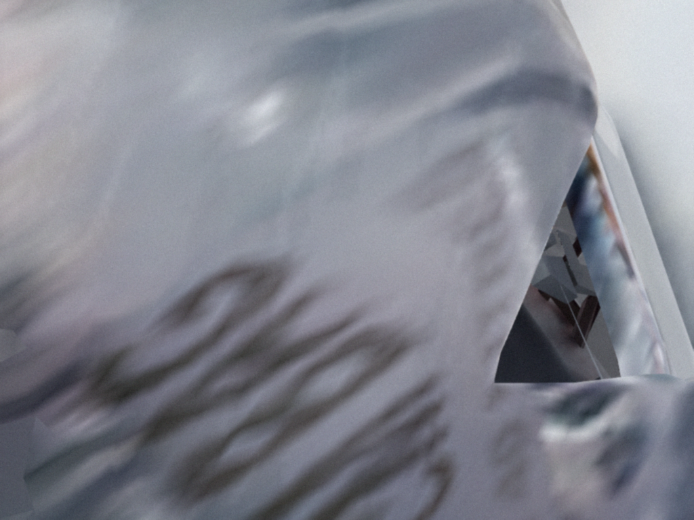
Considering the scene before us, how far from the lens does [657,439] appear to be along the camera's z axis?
78.9 cm

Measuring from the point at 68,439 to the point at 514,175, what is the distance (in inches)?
6.27

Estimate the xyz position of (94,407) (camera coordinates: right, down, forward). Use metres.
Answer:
(-0.077, 0.045, 0.762)

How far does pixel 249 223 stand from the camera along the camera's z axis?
76.7 cm

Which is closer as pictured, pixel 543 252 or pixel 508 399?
pixel 508 399

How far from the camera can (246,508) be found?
0.759 meters

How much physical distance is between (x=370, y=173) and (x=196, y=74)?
0.203 ft

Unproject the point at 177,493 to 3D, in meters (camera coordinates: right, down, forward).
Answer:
(-0.052, 0.072, 0.761)

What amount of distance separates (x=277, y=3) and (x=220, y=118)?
4.0cm

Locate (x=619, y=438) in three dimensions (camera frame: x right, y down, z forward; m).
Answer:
(0.086, 0.056, 0.786)

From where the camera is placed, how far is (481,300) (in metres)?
0.766

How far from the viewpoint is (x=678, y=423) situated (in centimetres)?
79.2

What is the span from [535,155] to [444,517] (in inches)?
4.54

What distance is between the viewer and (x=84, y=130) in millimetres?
767

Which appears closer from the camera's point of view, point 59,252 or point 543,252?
point 59,252

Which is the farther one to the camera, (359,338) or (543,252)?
(543,252)

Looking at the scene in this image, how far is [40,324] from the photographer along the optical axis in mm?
764

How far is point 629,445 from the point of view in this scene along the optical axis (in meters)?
0.787

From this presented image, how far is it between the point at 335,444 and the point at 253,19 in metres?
0.134

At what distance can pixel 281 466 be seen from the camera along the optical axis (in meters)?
0.759

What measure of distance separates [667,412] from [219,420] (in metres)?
0.143
